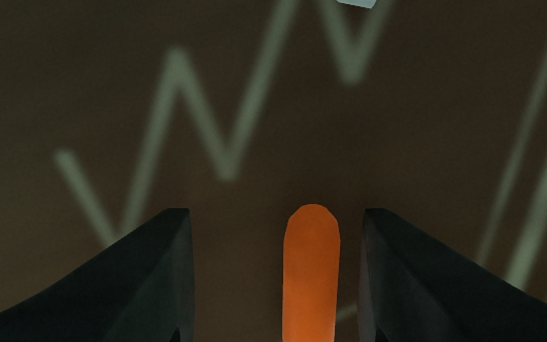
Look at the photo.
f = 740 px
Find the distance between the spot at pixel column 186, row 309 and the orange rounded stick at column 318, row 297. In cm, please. 1.6
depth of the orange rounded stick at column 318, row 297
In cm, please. 8.8
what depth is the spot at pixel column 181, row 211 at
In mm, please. 83
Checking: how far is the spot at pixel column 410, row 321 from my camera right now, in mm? 61
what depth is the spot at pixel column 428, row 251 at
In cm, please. 6.6
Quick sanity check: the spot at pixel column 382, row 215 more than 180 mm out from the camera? no
